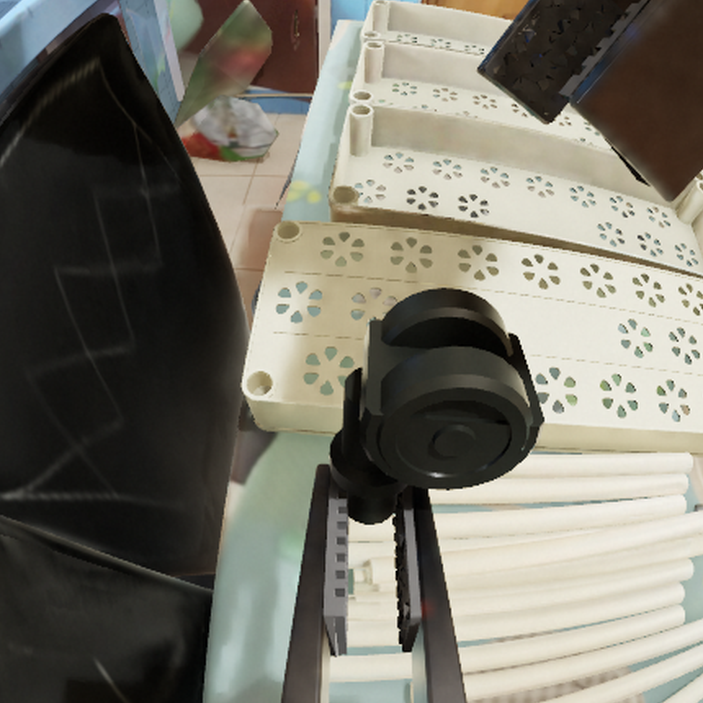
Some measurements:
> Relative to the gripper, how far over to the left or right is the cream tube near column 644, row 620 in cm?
Measured sideways from the fingers, the position of the cream tube near column 644, row 620 is 17.7 centimetres to the right.
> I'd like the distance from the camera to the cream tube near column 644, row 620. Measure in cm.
In camera coordinates, the cream tube near column 644, row 620 has a depth of 24.2 centimetres.
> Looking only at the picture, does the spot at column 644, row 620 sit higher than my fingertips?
No.
